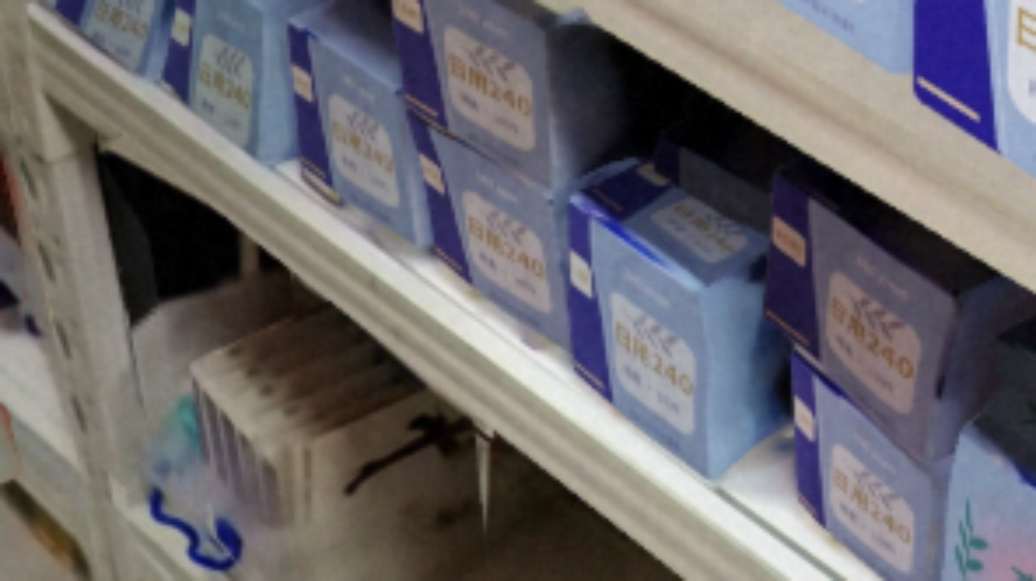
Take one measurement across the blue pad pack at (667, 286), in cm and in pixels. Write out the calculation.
Real size: about 17.0 cm
Opposite edges: (639, 165), (713, 482)
Size in the image = sqrt((713 - 639)^2 + (482 - 165)^2) = 326 px
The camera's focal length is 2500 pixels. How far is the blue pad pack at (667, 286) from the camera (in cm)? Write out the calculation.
Distance = focal length * real size / size in the image = 2500 * 17.0 / 326 = 130.4 cm
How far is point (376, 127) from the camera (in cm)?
140.8
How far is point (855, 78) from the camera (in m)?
1.107
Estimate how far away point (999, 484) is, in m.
1.096
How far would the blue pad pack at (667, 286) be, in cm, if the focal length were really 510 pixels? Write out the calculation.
Distance = focal length * real size / size in the image = 510 * 17.0 / 326 = 26.6 cm
